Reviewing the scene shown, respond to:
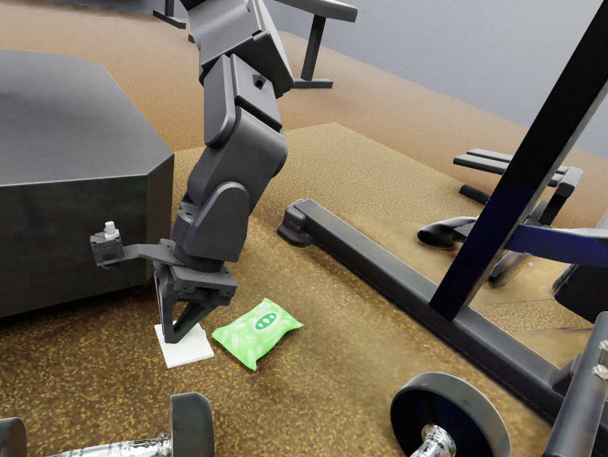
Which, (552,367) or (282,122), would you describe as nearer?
(552,367)

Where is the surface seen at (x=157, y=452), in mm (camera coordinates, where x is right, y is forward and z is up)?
(-165, 437, -253)

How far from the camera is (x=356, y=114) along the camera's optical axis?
2035mm

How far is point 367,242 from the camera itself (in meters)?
0.893

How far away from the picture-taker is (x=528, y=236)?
2.040 feet

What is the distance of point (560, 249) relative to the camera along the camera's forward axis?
593mm

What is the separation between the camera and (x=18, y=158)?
0.507 m

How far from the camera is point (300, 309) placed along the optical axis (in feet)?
2.499

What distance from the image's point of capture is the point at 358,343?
723 millimetres

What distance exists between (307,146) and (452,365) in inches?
39.20

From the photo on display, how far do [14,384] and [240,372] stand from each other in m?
0.304

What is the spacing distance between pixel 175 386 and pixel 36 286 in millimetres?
243

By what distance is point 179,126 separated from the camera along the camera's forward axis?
4.493 ft

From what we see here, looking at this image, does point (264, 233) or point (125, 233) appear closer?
point (125, 233)

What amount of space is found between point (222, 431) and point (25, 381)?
27.6cm

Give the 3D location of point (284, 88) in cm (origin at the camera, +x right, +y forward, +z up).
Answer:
(-2.6, 50.7, 18.4)

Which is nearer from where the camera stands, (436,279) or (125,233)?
(125,233)
